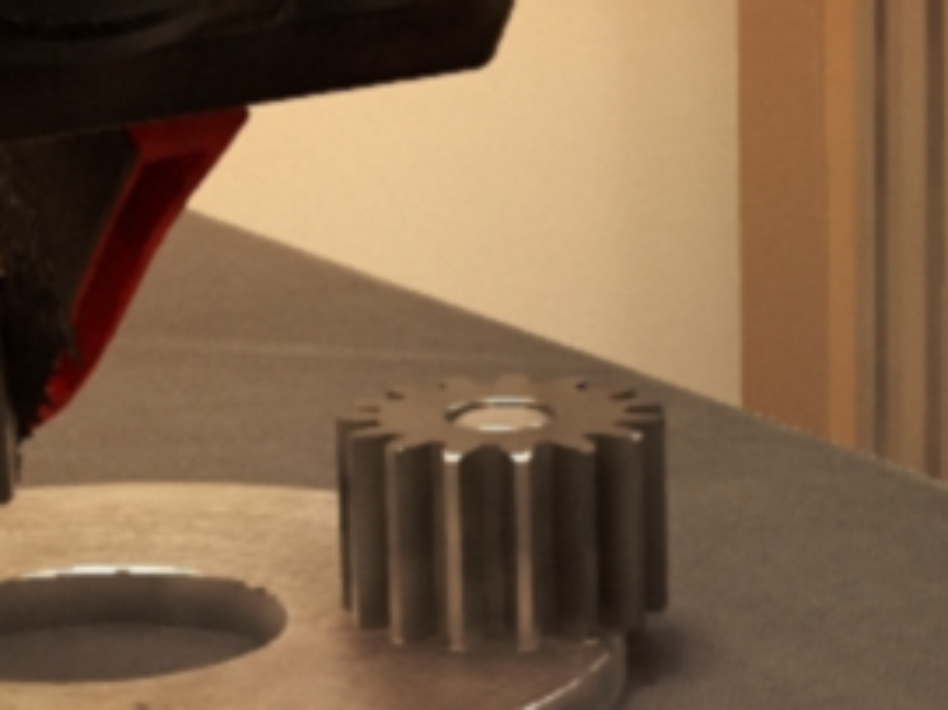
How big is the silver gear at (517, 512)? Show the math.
Actual size ≈ 4.2 cm
Edge pixels: (339, 518), (668, 507)
Size in pixels = √((668 − 339)² + (518 − 507)²) = 329 px
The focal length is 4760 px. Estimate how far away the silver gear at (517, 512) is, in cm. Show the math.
Depth = focal length × actual size / size in pixels = 4760 × 4.2 / 329 = 60.8 cm
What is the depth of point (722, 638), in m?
0.631
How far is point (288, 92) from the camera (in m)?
0.504
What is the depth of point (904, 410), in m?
1.750
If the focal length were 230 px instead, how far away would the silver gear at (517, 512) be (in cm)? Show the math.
Depth = focal length × actual size / size in pixels = 230 × 4.2 / 329 = 2.9 cm
